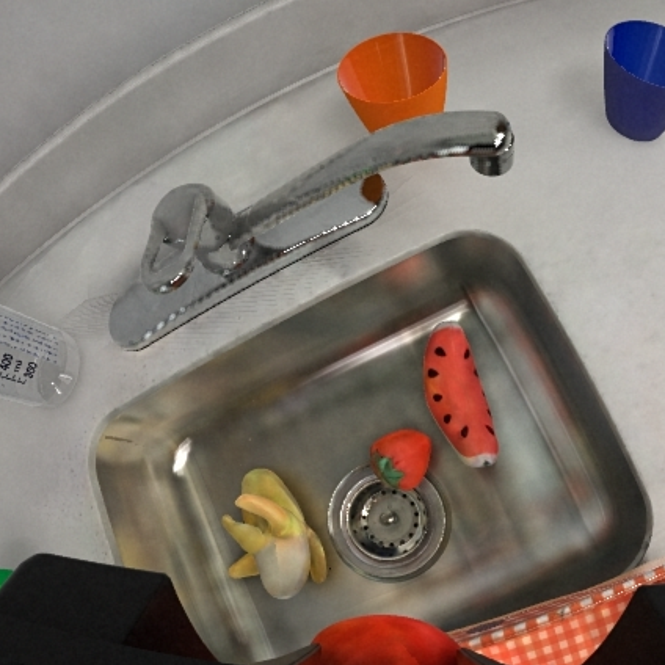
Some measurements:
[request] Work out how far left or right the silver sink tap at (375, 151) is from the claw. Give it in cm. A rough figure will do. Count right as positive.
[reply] -1
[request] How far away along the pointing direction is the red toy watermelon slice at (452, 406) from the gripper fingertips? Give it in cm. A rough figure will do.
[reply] 30
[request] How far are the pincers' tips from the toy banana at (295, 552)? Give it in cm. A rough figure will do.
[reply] 30
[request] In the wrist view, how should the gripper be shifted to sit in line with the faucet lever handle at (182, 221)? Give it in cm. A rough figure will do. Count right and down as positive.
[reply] (-13, -12)
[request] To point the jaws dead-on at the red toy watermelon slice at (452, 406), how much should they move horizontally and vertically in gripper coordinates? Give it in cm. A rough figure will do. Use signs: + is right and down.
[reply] (5, 4)
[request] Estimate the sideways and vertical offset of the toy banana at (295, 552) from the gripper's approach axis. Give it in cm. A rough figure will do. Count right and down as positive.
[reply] (-8, 16)
